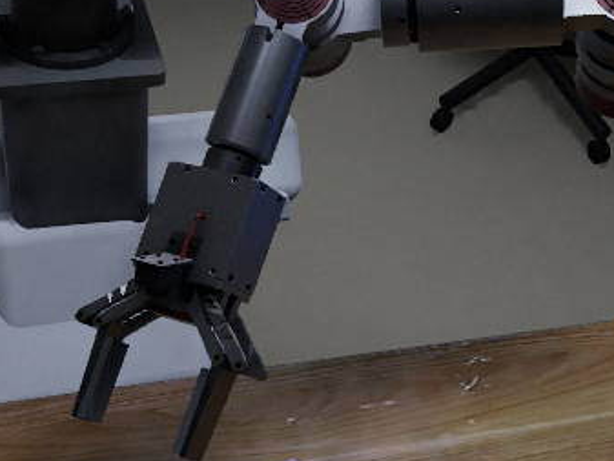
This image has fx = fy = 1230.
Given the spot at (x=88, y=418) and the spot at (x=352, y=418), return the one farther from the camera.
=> the spot at (x=352, y=418)
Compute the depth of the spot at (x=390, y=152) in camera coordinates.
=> 278.5 cm
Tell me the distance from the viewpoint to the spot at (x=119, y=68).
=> 117.4 cm
